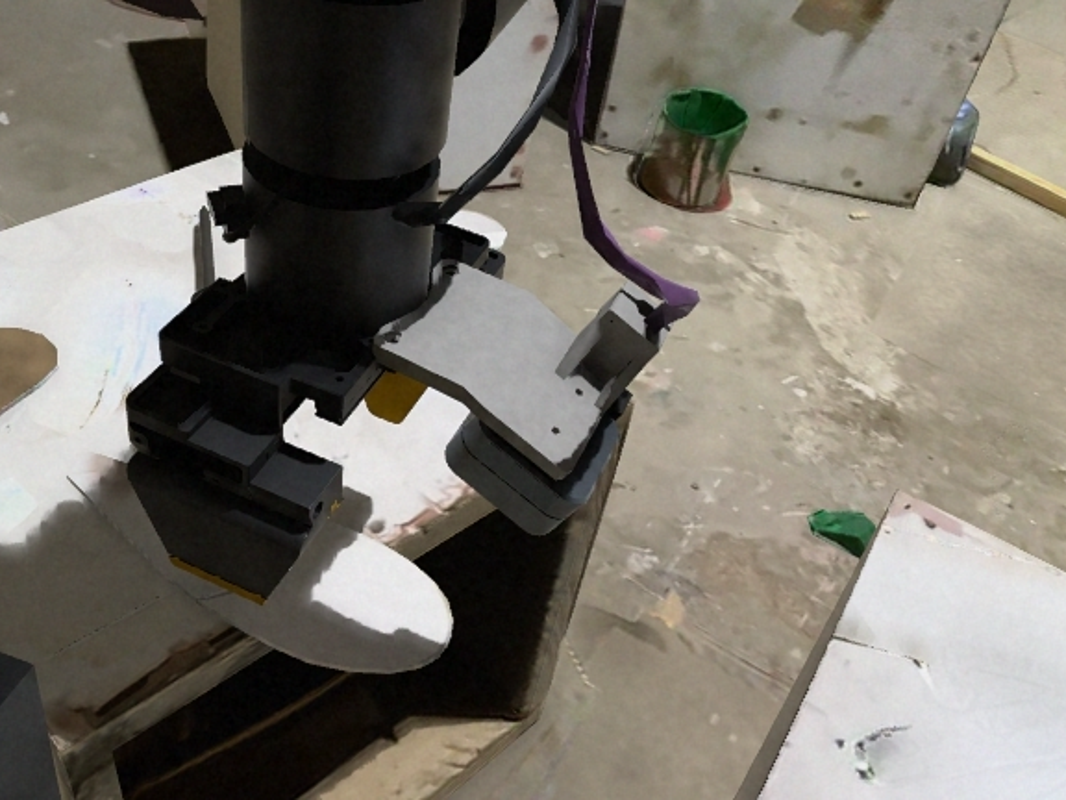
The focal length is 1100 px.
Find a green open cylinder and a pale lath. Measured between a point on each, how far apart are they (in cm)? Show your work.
Green open cylinder: at (689, 141), depth ≈ 125.1 cm
Pale lath: at (1039, 193), depth ≈ 140.1 cm
Offset in the image plane ≈ 47.2 cm
Depth offset = 140.1 - 125.1 = 15.0 cm
Total distance = sqrt(offset in the image plane^2 + depth offset^2) = sqrt(47.2^2 + 15.0^2) = 49.5 cm
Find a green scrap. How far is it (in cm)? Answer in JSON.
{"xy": [854, 536], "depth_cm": 92.0}
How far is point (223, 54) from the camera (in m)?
1.260
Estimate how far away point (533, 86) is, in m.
1.189
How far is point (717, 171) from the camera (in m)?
1.275
